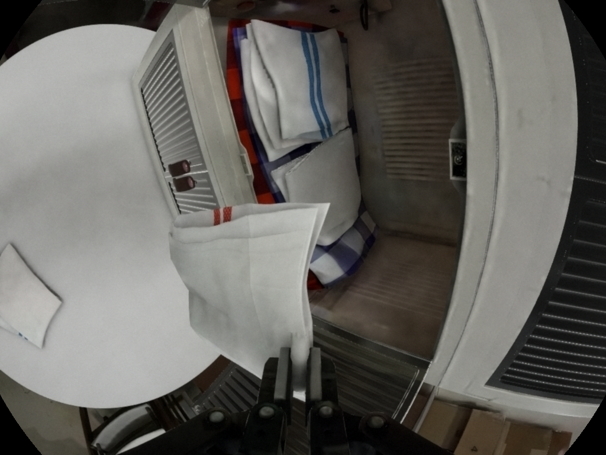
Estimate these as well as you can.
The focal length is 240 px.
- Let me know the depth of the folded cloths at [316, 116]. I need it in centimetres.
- Maybe 25.6 centimetres.
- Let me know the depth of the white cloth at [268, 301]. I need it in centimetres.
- Maybe 11.6 centimetres.
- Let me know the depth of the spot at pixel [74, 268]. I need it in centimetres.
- Maybe 30.9 centimetres.
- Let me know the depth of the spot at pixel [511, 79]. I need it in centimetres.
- Maybe 6.2 centimetres.
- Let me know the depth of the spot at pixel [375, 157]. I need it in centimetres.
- Maybe 42.7 centimetres.
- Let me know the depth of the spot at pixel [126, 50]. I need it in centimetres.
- Maybe 30.2 centimetres.
